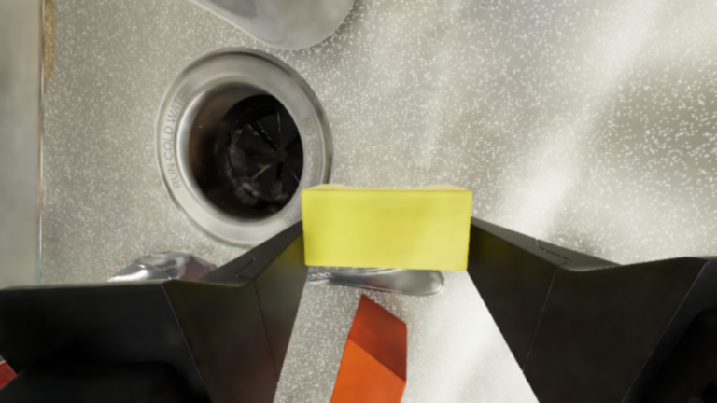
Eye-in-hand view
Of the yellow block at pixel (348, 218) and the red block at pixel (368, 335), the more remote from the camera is the red block.
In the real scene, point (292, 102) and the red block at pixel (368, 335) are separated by 13 cm, point to point.
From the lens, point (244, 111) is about 19 cm away.
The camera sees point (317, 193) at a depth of 9 cm.
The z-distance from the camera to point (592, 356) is 5 cm.
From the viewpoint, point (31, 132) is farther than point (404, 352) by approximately 4 cm.
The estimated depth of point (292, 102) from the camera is 14 cm.
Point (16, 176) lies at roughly 17 cm from the camera.
